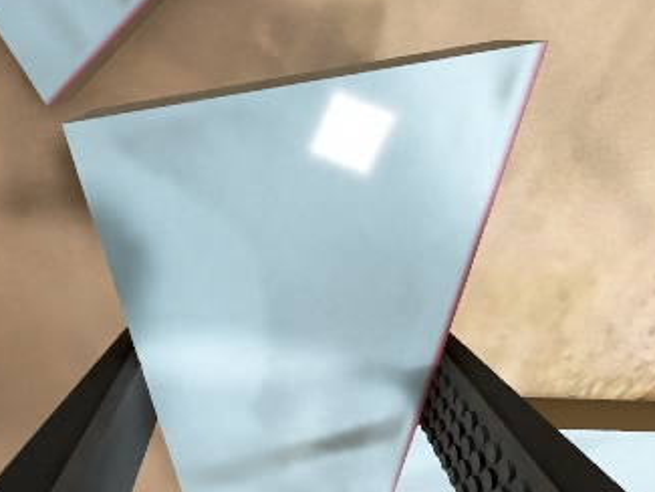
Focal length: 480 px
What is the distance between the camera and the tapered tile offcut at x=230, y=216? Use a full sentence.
The camera sees the tapered tile offcut at x=230, y=216 at a depth of 0.081 meters.

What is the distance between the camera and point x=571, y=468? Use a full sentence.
The camera sees point x=571, y=468 at a depth of 0.069 meters.

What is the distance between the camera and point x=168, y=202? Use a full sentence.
The camera sees point x=168, y=202 at a depth of 0.079 meters.

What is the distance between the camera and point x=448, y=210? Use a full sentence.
The camera sees point x=448, y=210 at a depth of 0.086 meters.

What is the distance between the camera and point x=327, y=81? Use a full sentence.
The camera sees point x=327, y=81 at a depth of 0.075 meters.

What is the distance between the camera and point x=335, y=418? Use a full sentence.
The camera sees point x=335, y=418 at a depth of 0.102 meters.

